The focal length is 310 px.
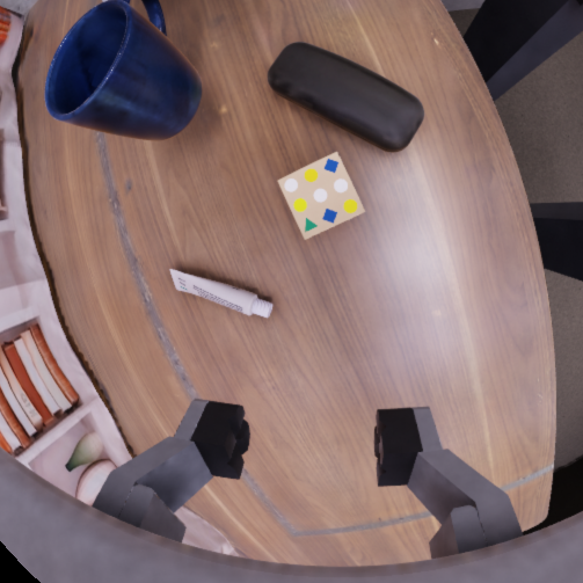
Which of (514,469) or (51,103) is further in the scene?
(514,469)

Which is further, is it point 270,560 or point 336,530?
point 270,560

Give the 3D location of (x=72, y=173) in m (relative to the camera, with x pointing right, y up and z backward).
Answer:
(-0.342, 0.161, -0.364)

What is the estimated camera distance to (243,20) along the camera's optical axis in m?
0.262

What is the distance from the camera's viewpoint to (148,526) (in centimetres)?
4.9

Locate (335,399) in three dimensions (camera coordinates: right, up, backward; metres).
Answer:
(0.049, -0.130, -0.351)

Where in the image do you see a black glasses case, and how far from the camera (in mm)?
[303, 74], 234 mm

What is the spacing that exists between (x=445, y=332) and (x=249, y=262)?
22.6cm

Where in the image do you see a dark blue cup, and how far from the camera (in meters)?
(111, 55), 0.155 meters

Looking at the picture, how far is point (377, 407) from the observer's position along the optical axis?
34.3cm

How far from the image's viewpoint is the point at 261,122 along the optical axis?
0.952 ft

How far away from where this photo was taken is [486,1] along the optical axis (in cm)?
31.9

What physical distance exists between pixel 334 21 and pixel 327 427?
48.3 cm

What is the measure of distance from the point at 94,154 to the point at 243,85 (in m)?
0.241

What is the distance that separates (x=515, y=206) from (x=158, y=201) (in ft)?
1.336

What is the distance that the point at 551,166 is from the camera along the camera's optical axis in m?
0.871

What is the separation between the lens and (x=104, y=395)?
0.451 metres

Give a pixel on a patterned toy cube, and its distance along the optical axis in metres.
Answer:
[333,196], 0.241 metres

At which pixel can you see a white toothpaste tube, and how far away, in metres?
[187,283], 0.335 metres

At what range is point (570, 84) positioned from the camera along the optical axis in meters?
0.725

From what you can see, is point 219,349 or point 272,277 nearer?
point 272,277
